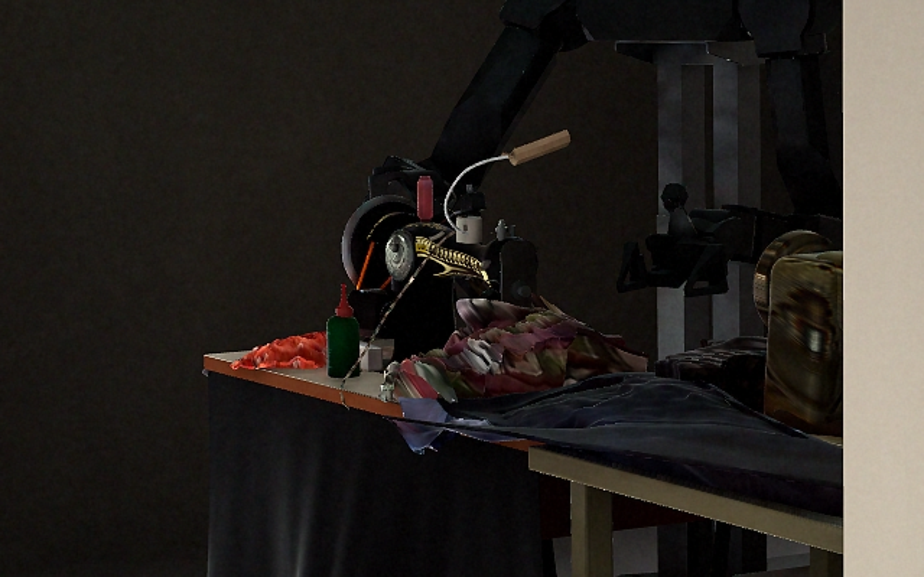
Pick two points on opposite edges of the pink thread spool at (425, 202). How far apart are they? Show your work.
Actual size: about 5.9 cm
Edge pixels: (425, 175), (425, 221)
Apparent size = 221 - 175 = 46 px
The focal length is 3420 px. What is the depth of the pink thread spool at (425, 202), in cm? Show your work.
Distance from the camera = focal length * actual size / apparent size = 3420 * 5.9 / 46 = 438.7 cm
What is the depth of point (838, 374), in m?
3.624
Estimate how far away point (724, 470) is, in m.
3.474
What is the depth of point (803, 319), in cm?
364.0
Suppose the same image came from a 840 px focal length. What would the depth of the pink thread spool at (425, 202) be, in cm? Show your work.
Distance from the camera = focal length * actual size / apparent size = 840 * 5.9 / 46 = 107.7 cm
